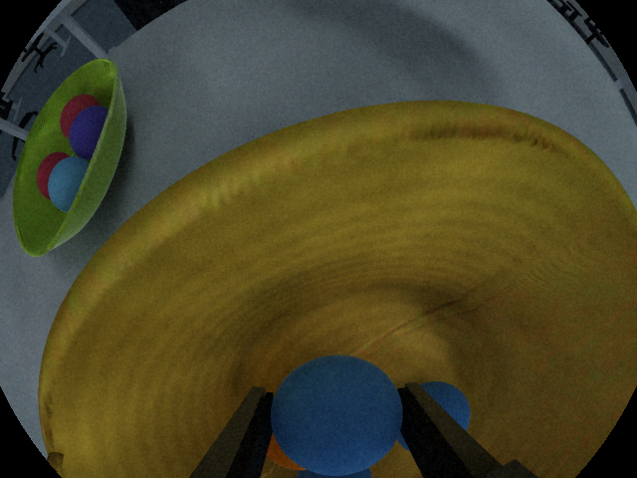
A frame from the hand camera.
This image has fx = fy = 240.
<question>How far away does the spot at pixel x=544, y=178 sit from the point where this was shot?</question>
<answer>0.030 meters</answer>
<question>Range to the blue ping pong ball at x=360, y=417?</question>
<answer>0.044 meters</answer>
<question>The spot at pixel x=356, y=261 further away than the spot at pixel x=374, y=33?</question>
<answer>no</answer>
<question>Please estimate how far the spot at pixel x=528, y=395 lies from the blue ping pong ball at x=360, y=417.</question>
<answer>0.120 meters</answer>
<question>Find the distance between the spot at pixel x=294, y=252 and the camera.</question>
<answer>0.050 meters</answer>
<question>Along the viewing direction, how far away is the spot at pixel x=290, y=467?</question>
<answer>0.068 meters</answer>
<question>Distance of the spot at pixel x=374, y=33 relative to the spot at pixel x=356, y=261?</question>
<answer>0.180 meters</answer>
